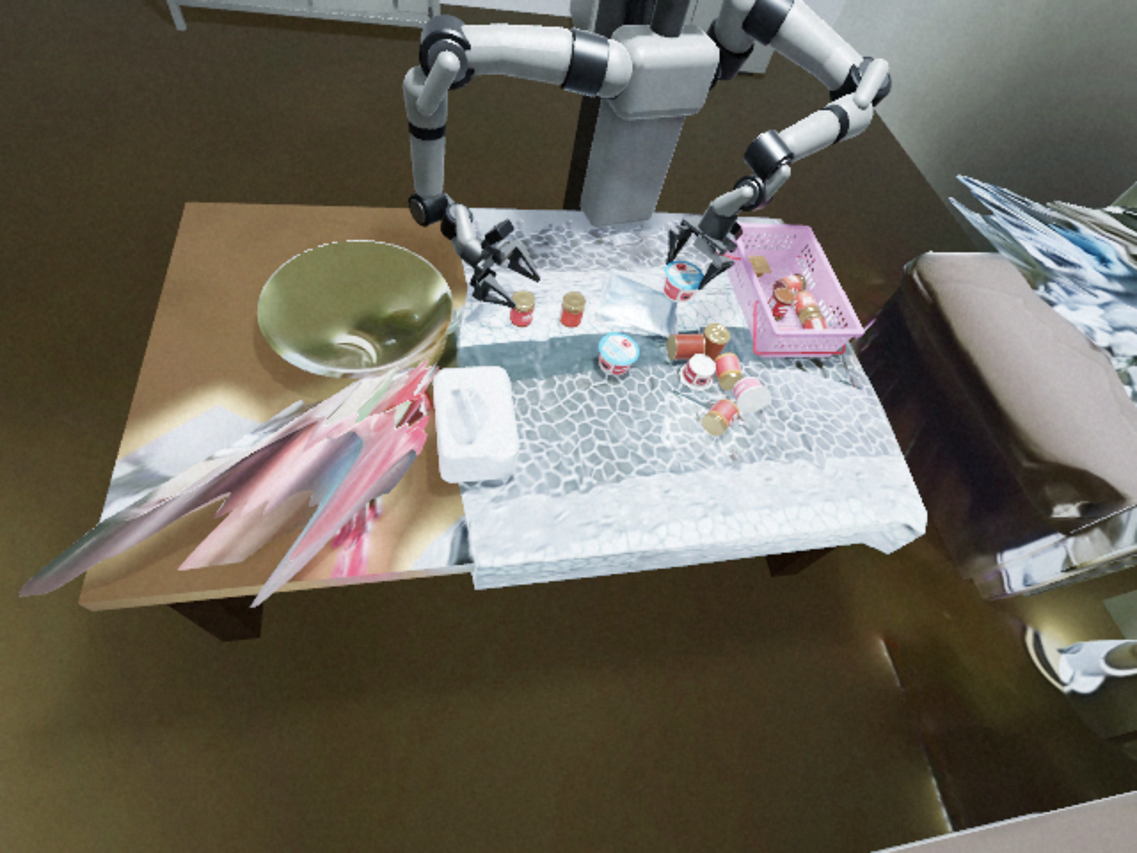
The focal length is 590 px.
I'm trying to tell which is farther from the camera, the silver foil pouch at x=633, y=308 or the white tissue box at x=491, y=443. The silver foil pouch.
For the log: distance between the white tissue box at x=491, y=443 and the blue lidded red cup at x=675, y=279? 50.2 cm.
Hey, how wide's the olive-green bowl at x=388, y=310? 34.4 cm.
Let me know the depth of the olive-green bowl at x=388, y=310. 116.8 cm.
